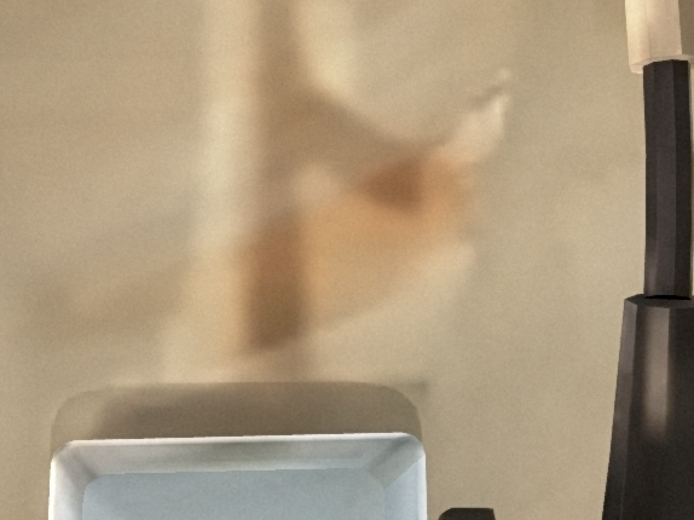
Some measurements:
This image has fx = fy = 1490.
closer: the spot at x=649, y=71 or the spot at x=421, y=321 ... the spot at x=649, y=71
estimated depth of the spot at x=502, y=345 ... 13 inches
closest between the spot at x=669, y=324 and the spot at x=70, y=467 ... the spot at x=669, y=324
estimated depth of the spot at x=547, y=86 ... 14 inches
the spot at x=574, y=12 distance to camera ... 14 inches
